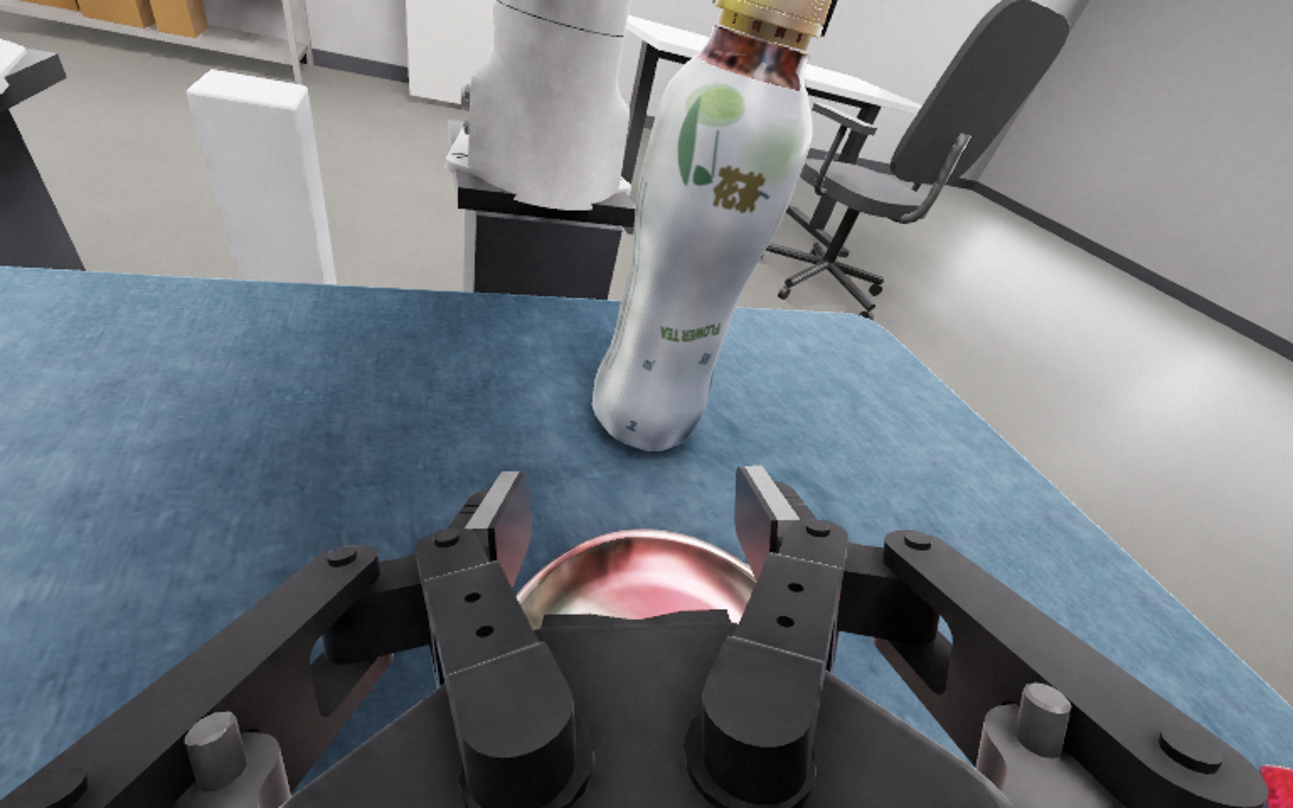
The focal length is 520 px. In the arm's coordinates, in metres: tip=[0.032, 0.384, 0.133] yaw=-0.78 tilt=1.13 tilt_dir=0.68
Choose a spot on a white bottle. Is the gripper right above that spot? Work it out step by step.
White bottle: pixel (660, 357)
Going straight down, the gripper lands at: (587, 632)
Offset right in the image ≈ 0.019 m
Offset up in the image ≈ 0.105 m
Image right, in the arm's axes = (cos(yaw), sin(yaw)) = (cos(-0.78), sin(-0.78)) = (0.711, -0.703)
Image up, in the arm's axes = (-sin(yaw), cos(yaw)) = (0.703, 0.711)
Move = offset right · image right + offset up · image up = 0.019 · (0.711, -0.703) + 0.105 · (0.703, 0.711) = (0.087, 0.061) m
New position = tip + move = (0.032, 0.384) + (0.087, 0.061) = (0.119, 0.445) m
Length of the move = √(0.087² + 0.061²) = 0.106 m
Lined up (within 0.02 m)? 0.106 ≥ 0.02, so no
